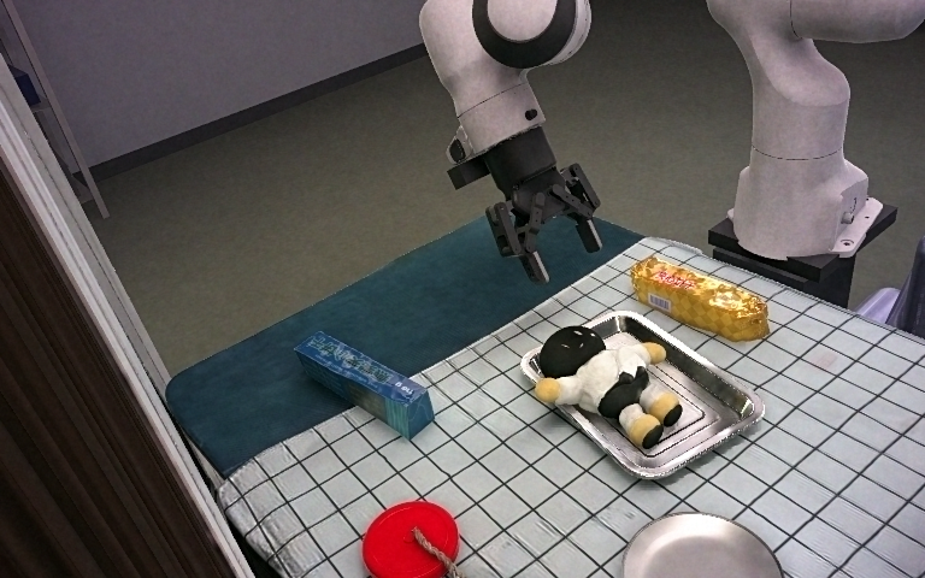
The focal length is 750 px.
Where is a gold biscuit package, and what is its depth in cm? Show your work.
Pixel: (688, 307)
Endpoints: (631, 274), (768, 327)
Apparent size = sqrt((768 - 631)^2 + (327 - 274)^2) = 147 px
Real size ≈ 18.2 cm
Distance = focal length * real size / apparent size = 750 * 18.2 / 147 = 92.9 cm
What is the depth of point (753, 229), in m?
1.024
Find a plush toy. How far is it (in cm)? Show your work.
Pixel: (624, 376)
Endpoints: (543, 346), (682, 410)
Apparent size = sqrt((682 - 543)^2 + (410 - 346)^2) = 153 px
Real size ≈ 16.3 cm
Distance = focal length * real size / apparent size = 750 * 16.3 / 153 = 79.9 cm
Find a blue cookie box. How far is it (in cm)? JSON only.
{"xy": [413, 411], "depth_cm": 83.1}
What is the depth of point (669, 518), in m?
0.696
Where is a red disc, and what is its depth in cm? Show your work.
Pixel: (408, 554)
Endpoints: (362, 539), (459, 539)
Apparent size = 459 - 362 = 97 px
Real size ≈ 9.4 cm
Distance = focal length * real size / apparent size = 750 * 9.4 / 97 = 72.7 cm
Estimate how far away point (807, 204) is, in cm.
96.8
